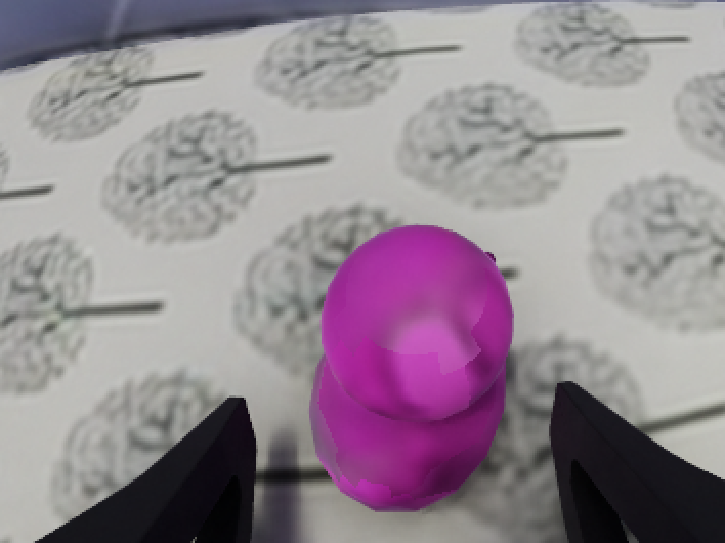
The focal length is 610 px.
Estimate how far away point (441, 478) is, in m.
0.101
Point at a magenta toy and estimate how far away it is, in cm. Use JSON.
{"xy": [427, 408], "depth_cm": 9.8}
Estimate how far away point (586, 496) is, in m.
0.091
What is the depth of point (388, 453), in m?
0.099
